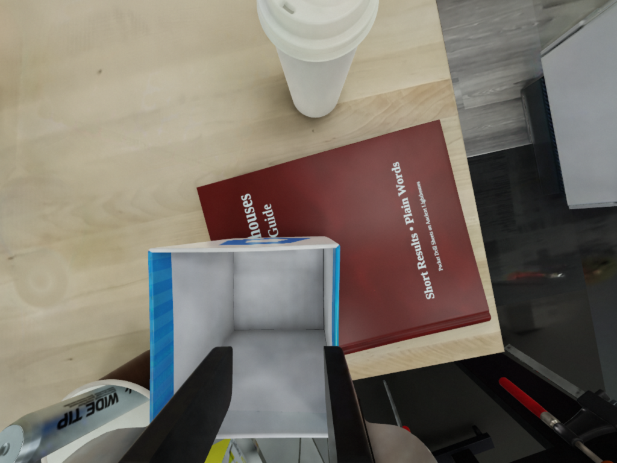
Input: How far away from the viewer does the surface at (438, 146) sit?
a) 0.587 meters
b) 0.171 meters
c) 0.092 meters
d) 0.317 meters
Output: b
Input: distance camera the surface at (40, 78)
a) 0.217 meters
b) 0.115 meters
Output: a
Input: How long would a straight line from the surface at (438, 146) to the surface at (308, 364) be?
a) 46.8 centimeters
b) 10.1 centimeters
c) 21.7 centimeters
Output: c
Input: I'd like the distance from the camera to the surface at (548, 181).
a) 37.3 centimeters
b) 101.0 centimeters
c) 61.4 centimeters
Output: b
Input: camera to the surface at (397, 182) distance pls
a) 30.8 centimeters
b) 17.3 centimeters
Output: b
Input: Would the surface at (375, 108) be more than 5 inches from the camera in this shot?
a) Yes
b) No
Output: a
